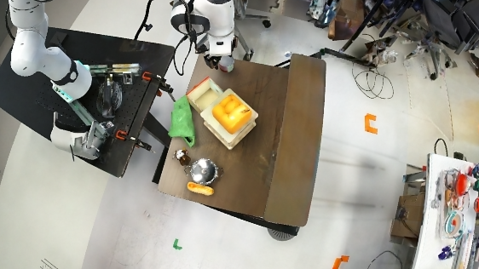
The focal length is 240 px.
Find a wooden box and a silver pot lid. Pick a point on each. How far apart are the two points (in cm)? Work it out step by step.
Wooden box: at (213, 94), depth ≈ 97.5 cm
Silver pot lid: at (204, 168), depth ≈ 84.7 cm
Offset across the image ≈ 27.6 cm
Depth offset = 97.5 - 84.7 = 12.8 cm
Total distance = √(offset across the image² + depth offset²) = √(27.6² + 12.8²) = 30.4 cm
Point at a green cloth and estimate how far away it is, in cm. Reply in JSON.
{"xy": [181, 111], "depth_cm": 95.9}
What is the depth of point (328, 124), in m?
1.593
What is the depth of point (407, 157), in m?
1.414
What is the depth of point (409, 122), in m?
1.512
